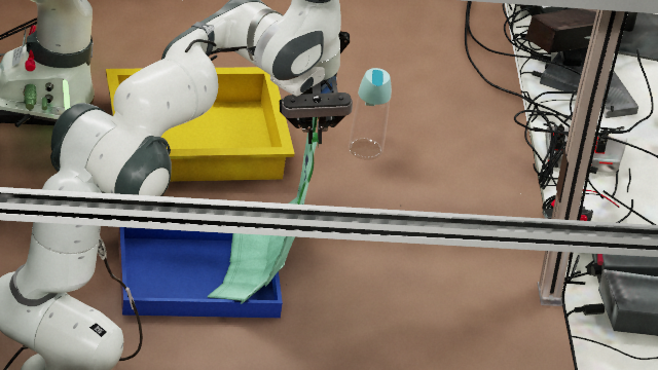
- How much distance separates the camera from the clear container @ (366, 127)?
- 509 cm.
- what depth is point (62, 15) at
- 497 cm.
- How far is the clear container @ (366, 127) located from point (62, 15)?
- 66 cm.
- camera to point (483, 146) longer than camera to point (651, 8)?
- Yes.
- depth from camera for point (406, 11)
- 557 cm.
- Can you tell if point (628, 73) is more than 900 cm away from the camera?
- No.
